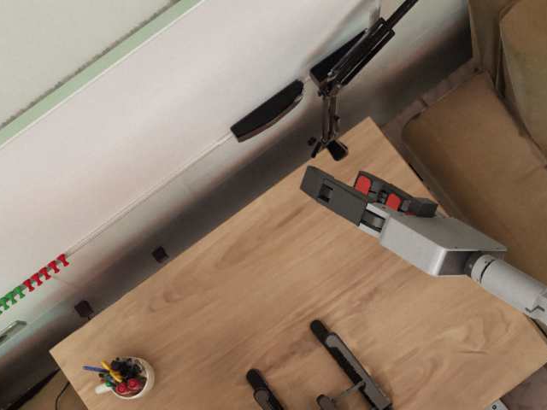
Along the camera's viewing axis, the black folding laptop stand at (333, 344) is 1.81m out.
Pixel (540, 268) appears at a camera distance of 2.08m.
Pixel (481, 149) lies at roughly 2.14m from the camera.
